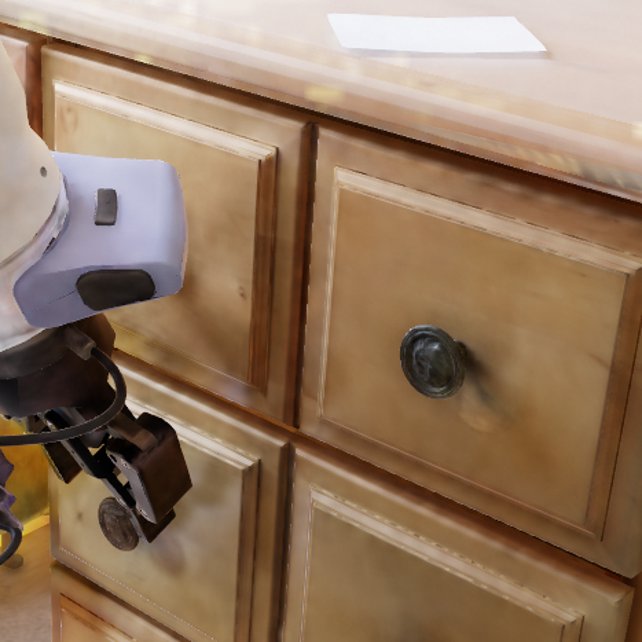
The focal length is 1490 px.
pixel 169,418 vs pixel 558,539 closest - pixel 558,539
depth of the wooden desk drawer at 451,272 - 62 cm
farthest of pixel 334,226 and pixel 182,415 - pixel 182,415
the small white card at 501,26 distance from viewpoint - 67 cm
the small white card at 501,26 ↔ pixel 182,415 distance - 25 cm
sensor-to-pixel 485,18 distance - 69 cm
